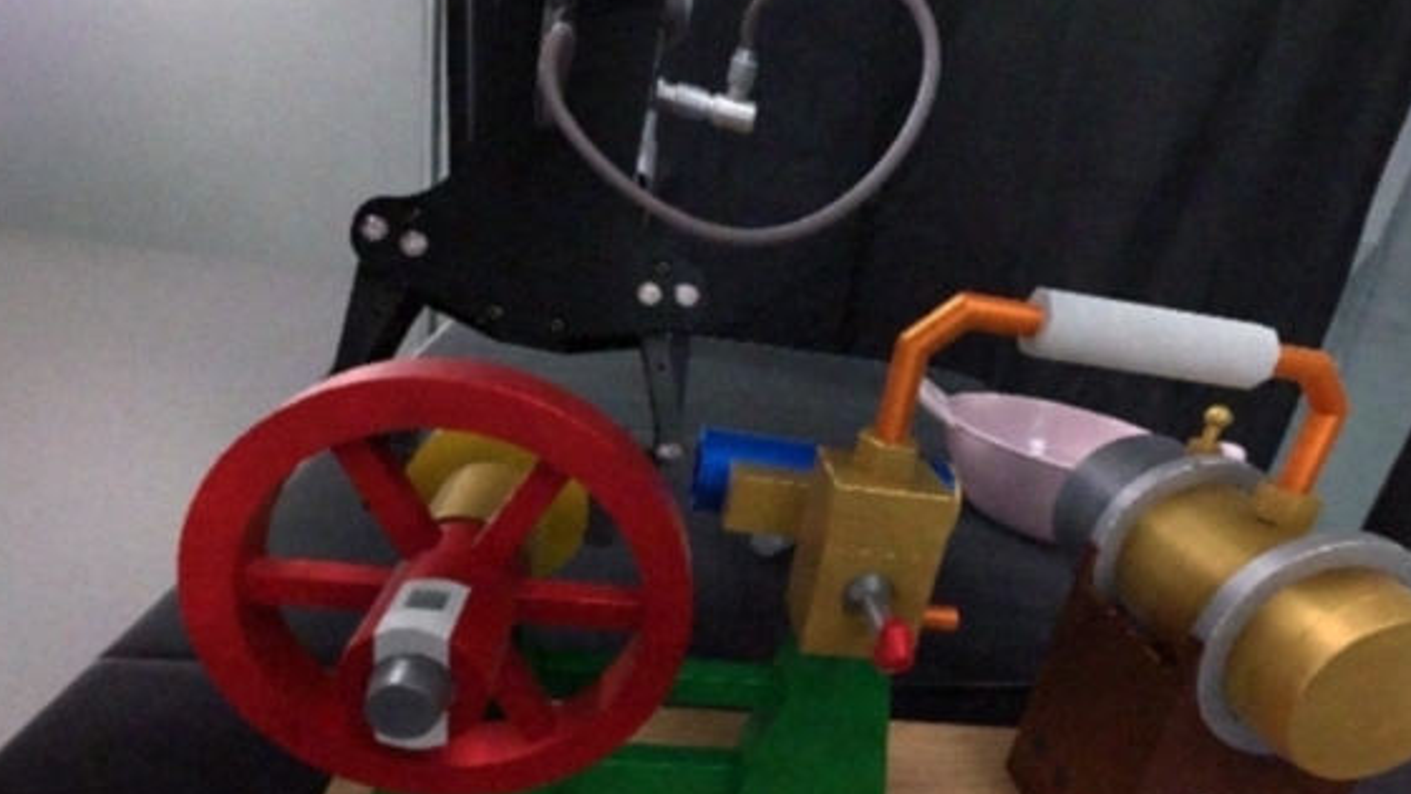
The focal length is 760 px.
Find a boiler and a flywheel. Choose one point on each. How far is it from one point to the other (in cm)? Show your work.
Boiler: at (1339, 651), depth ≈ 16.9 cm
Flywheel: at (462, 593), depth ≈ 14.2 cm
Difference in the image plane ≈ 18.5 cm
Depth difference = 16.9 − 14.2 = 2.7 cm
Distance = √(difference in the image plane² + depth difference²) = √(18.5² + 2.7²) = 18.7 cm
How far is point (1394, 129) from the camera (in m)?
0.711
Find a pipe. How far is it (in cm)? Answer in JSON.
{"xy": [1092, 331], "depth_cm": 17.5}
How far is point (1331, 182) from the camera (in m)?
0.743
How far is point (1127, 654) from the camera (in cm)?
21.5
